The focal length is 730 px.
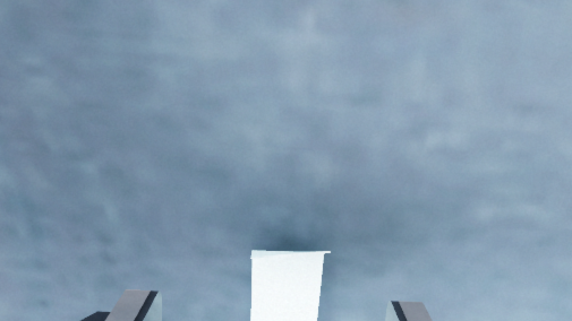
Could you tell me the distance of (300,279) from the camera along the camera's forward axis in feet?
0.634

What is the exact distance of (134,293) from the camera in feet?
0.477

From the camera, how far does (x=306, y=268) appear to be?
19.1cm

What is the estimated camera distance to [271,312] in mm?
201

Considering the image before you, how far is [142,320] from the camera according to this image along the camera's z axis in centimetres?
13.2

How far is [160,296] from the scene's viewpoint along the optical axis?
15.0cm

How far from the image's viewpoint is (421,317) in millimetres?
140

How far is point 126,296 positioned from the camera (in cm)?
14.3

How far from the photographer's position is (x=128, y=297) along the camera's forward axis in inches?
5.63
